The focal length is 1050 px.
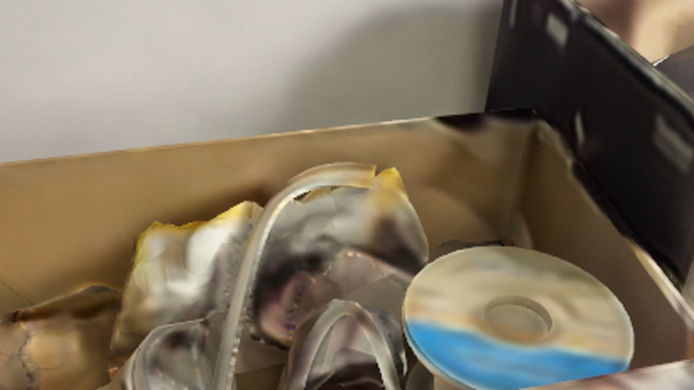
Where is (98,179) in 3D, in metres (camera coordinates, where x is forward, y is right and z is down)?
(0.261, -0.062, -0.004)

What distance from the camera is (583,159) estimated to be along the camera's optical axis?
0.895 feet

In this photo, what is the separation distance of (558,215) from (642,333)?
46mm

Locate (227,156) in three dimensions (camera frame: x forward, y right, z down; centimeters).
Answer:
(26.8, -3.1, -1.0)

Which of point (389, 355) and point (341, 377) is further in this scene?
point (341, 377)

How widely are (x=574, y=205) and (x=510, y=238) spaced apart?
0.04 metres

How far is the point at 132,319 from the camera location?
249 mm

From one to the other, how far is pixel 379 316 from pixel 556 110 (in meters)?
0.09

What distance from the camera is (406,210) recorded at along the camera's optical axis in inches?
10.56

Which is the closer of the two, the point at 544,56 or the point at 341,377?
the point at 341,377

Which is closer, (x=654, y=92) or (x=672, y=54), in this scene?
(x=654, y=92)

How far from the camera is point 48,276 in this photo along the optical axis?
0.27 m

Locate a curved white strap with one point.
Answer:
[303, 183]

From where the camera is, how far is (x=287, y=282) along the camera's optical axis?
0.829 ft

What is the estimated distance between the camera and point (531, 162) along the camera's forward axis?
29.1cm

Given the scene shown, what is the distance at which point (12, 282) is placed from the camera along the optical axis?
272 millimetres

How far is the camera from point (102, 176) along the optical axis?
0.26 metres

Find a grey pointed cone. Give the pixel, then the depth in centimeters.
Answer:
(162, 372), 22.5 centimeters

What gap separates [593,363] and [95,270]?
0.13 meters
